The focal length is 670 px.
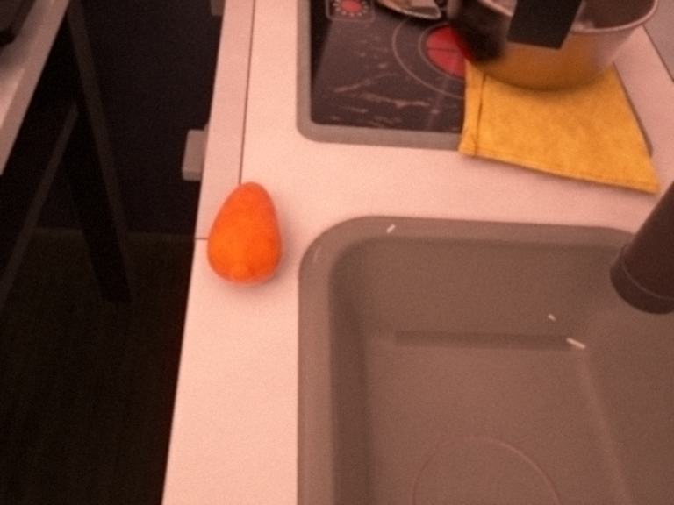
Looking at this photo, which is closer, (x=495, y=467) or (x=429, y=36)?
(x=495, y=467)

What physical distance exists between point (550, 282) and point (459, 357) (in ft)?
0.193

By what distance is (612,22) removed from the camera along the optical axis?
401 millimetres

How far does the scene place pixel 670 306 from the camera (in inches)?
9.49

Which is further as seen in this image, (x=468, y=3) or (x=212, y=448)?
(x=468, y=3)

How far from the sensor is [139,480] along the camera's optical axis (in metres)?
0.745

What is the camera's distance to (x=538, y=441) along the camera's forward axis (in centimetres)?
31.7

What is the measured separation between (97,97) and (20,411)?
381mm

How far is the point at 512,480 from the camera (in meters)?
0.304

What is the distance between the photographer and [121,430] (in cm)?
77.8

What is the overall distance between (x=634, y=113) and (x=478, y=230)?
144mm

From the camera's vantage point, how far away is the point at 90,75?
0.631 meters

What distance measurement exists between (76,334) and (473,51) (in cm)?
66.1

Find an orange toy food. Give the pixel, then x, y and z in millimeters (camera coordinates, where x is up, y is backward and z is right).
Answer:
(252, 215), at (15, -276, -35)

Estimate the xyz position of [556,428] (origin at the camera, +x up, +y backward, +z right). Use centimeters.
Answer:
(-8.4, -32.2, 10.6)

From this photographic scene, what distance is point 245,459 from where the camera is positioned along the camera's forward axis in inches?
9.65

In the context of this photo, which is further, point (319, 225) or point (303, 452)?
point (319, 225)

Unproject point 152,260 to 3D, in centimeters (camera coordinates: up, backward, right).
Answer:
(-1.2, -93.2, -25.7)
